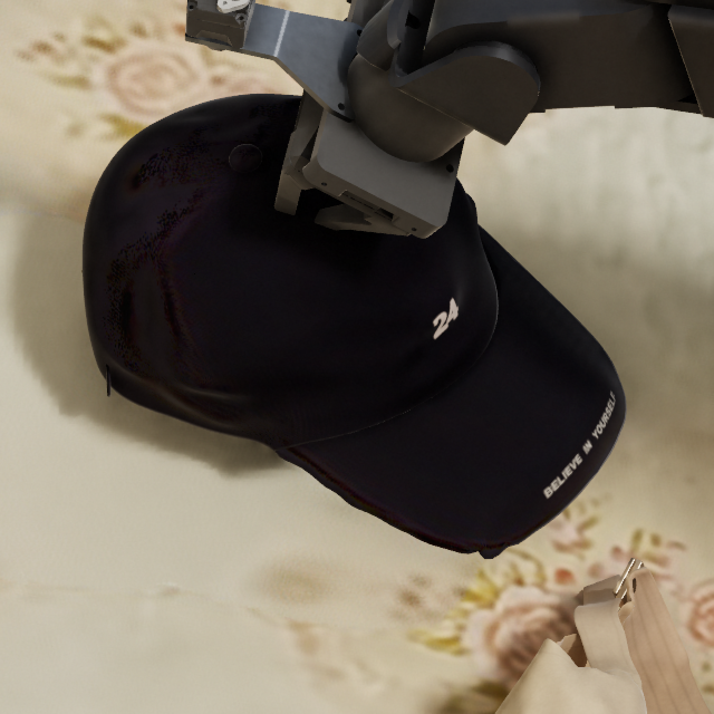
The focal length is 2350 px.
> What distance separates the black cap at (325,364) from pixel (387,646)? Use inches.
6.0 inches
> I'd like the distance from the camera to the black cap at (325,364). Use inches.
42.6 inches
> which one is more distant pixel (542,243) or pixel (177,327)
pixel (542,243)
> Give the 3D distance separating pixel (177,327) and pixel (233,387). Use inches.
1.6 inches
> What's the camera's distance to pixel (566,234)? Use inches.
49.8 inches
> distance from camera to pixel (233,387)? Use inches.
42.8 inches
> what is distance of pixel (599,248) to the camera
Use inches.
49.7 inches
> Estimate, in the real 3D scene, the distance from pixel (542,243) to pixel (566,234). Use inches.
0.6 inches
